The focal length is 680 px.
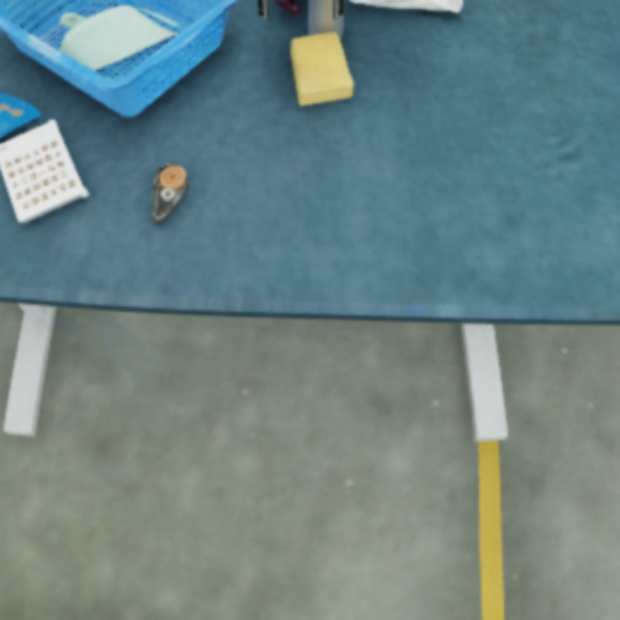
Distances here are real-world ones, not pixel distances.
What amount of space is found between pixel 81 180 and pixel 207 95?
216 mm

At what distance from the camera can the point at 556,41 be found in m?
0.98

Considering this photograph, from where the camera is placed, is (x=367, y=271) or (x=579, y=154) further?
(x=579, y=154)

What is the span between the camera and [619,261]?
78.9cm

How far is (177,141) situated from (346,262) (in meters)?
0.29

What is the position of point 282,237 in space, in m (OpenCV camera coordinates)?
(-0.033, -0.085, 0.801)

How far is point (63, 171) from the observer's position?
82.5 centimetres

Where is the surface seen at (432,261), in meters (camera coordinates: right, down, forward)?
(0.144, -0.057, 0.787)

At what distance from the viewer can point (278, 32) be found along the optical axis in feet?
3.18

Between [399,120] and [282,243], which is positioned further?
[399,120]

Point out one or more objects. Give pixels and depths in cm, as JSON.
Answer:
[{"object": "yellow block", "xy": [319, 77], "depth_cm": 88.3}, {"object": "white printed packet", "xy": [31, 186], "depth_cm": 81.4}, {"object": "light green dustpan", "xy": [111, 43], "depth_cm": 92.8}, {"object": "blue basket", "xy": [122, 88], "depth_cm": 78.0}]

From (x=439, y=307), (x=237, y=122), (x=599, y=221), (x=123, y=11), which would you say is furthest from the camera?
(x=123, y=11)

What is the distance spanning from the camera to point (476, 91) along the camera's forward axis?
3.009 feet

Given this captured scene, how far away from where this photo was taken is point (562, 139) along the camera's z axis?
878mm

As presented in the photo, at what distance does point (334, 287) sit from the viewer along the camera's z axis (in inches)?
30.34

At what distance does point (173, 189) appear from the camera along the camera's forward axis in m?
0.82

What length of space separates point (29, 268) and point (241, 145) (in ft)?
1.03
